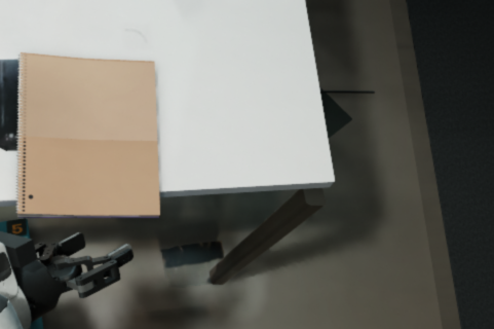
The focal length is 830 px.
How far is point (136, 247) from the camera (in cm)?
197.2
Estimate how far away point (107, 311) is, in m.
1.912
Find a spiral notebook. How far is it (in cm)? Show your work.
Pixel: (81, 149)
Edge pixels: (17, 135), (157, 135)
Span in the image = 157 − 17 = 140 px
Physical span ≈ 20.2 cm
Depth = focal length × physical span ÷ span in the image = 830 × 20.2 ÷ 140 = 119.8 cm
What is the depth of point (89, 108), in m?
1.249
